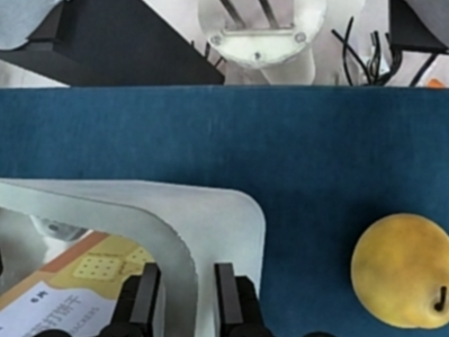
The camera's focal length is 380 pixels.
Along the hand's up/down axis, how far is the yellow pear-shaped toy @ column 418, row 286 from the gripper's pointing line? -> Down by 32 mm
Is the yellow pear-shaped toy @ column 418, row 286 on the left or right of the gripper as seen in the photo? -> Right
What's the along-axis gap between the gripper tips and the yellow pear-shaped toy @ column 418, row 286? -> 30 mm
